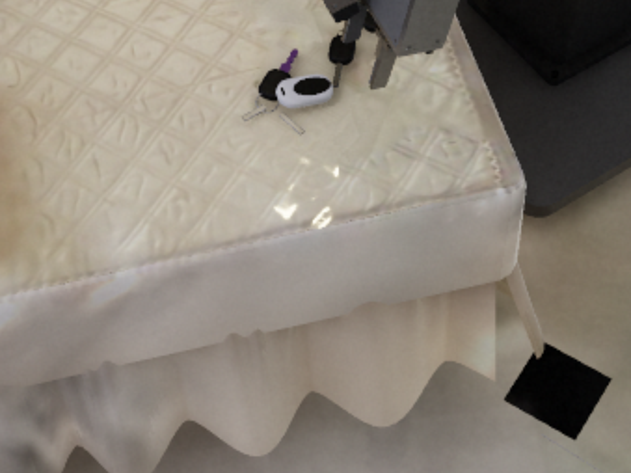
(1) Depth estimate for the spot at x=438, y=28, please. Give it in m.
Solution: 1.09 m
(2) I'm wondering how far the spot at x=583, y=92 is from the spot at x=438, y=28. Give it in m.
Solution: 0.71 m
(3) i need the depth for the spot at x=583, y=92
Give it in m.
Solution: 1.75 m
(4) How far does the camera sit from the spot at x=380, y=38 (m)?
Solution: 1.12 m
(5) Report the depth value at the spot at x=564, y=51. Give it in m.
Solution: 1.74 m
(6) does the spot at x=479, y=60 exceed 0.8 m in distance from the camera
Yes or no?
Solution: yes
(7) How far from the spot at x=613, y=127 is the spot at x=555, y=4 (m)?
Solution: 0.18 m
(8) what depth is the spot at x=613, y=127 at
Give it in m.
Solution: 1.72 m
